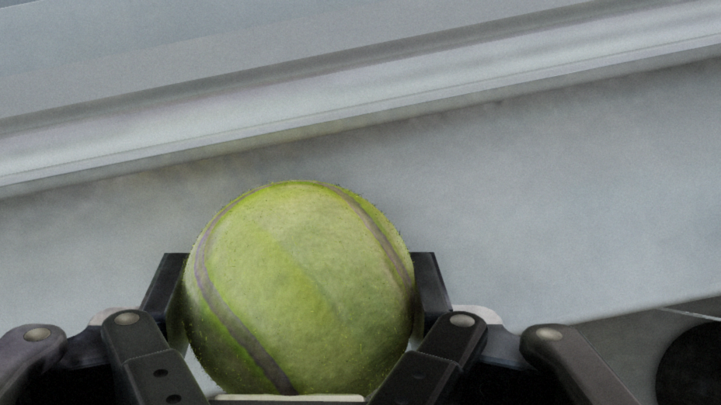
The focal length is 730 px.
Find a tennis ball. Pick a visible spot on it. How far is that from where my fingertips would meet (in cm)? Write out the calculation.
Where the fingertips would meet: pixel (301, 273), depth ≈ 21.7 cm
Tennis ball: pixel (335, 318), depth ≈ 17.1 cm
Forward = object depth - fingertip depth = 17.1 - 21.7 = -4.6 cm
Right of the fingertips ≈ 0.9 cm
Down from the fingertips ≈ 0.7 cm
Straight-line distance = √(forward² + right² + down²) = √((-4.6)² + 0.9² + 0.7²) = 4.7 cm
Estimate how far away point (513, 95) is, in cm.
24.4
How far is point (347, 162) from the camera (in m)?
0.25
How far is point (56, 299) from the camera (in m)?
0.26
